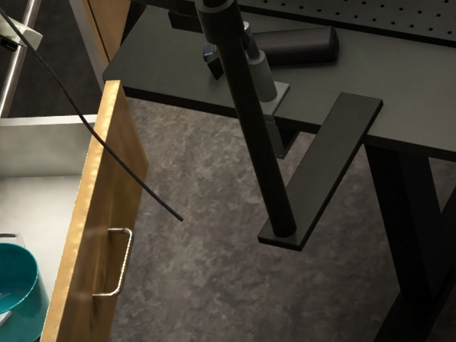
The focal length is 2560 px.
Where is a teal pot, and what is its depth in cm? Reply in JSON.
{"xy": [14, 291], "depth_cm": 306.5}
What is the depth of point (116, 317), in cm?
398.1
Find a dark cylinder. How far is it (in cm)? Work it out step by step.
Pixel: (298, 43)
Endpoints: (294, 29), (297, 64)
Span in the image = sqrt((297 - 294)**2 + (64 - 29)**2) = 35 px
True span ~ 4.4 cm
Depth = focal length * true span / span in the image = 2560 * 4.4 / 35 = 321.8 cm
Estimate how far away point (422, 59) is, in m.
3.13
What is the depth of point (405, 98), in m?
3.09
